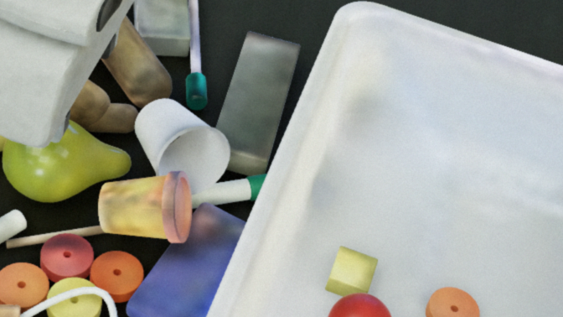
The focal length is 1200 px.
Calculate the distance from the yellow-orange tapered container @ (157, 207) to the white cup @ (184, 137). (in cm) Answer in JSON. -> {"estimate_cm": 10.8}
What's the range from the camera to point (542, 233)? (in cm) Answer in JSON. -> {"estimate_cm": 90.2}
Check which of point (560, 0) and point (311, 97) is farther from the camera. Answer in JSON. -> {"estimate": "point (560, 0)"}
What's the distance to the white cup @ (184, 137) from the camera position? (in cm) Answer in JSON. -> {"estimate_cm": 88.8}
Compute the depth of the yellow-orange tapered container @ (157, 207) in camera coordinates. (in cm) Answer in JSON. -> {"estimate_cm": 79.1}
I need to know which of point (16, 297) and point (45, 128) is farther from the camera. Answer in JSON. -> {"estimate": "point (16, 297)"}
Please tell me the depth of point (171, 162) as seen from the camera. (in cm) Answer in JSON. -> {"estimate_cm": 87.4}
What depth would a depth sensor at the camera report for point (176, 164)? (in cm) Answer in JSON. -> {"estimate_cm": 87.3}
